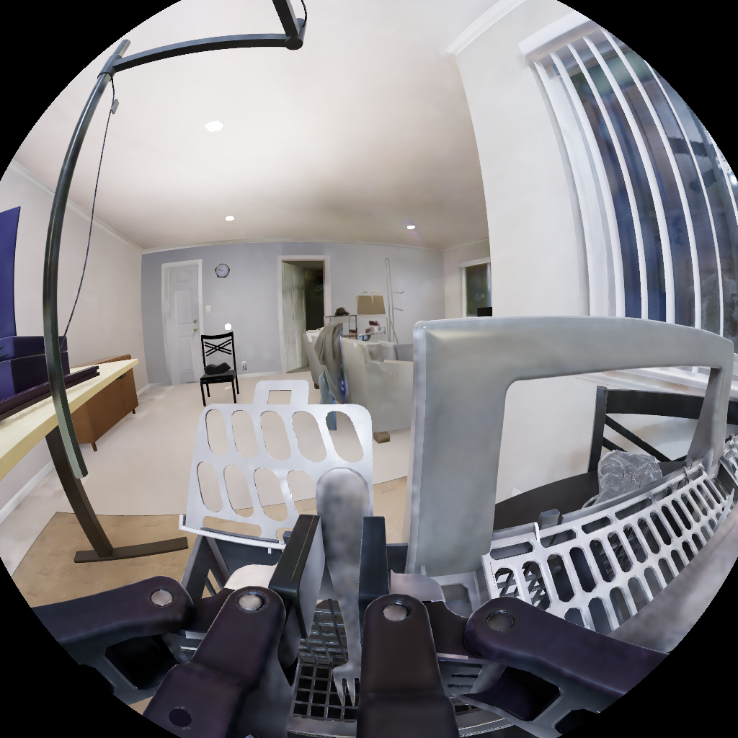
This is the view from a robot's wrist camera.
Question: Tell me the distance from the camera to pixel 449,452.
Options: 4 cm | 20 cm | 9 cm
Answer: 9 cm

Question: how far away is the chair at pixel 615,404 from pixel 287,536
Options: 111 cm | 61 cm
Answer: 61 cm

Question: Measure the straight-line distance from pixel 519,507 to pixel 473,424.
Options: 17 cm | 115 cm | 61 cm | 32 cm
Answer: 32 cm

Question: Pixel 473,424 and the chair at pixel 615,404: which one is nearer to the camera?
Options: pixel 473,424 | the chair at pixel 615,404
Answer: pixel 473,424

